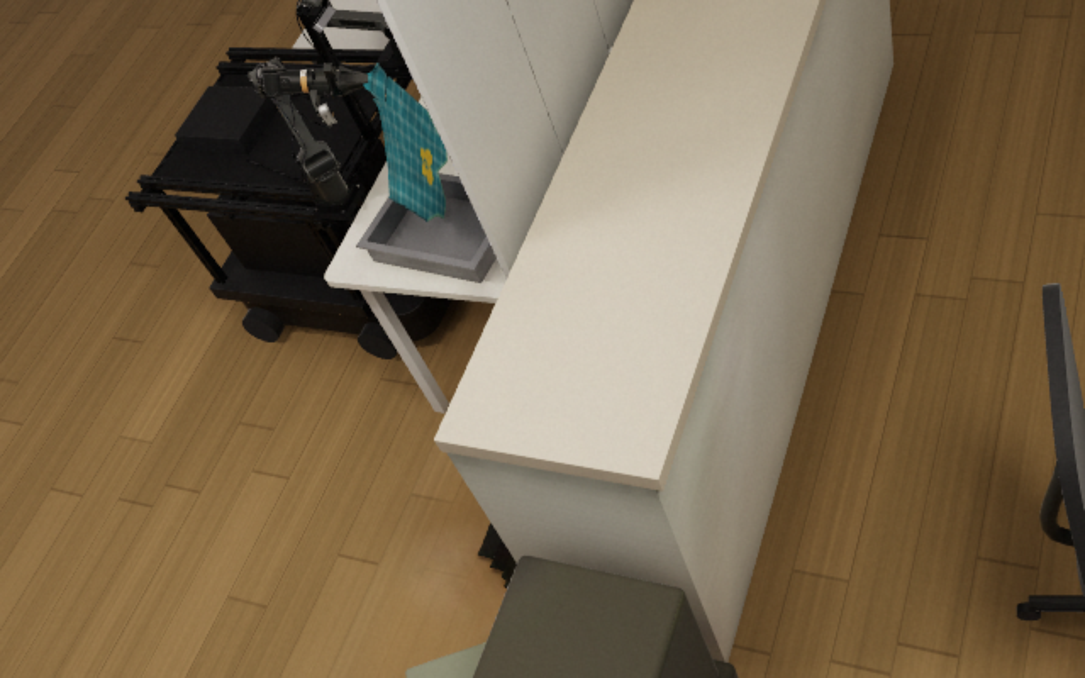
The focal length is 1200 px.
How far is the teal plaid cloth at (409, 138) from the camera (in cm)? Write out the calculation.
Physical span ≈ 36.5 cm
Opposite edges: (397, 84), (429, 220)
Span in pixels = sqrt((429 - 397)^2 + (220 - 84)^2) = 140 px
Distance = focal length * physical span / span in pixels = 1200 * 36.5 / 140 = 312.9 cm
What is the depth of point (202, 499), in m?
3.953
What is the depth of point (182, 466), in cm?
406.3
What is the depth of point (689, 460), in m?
2.610
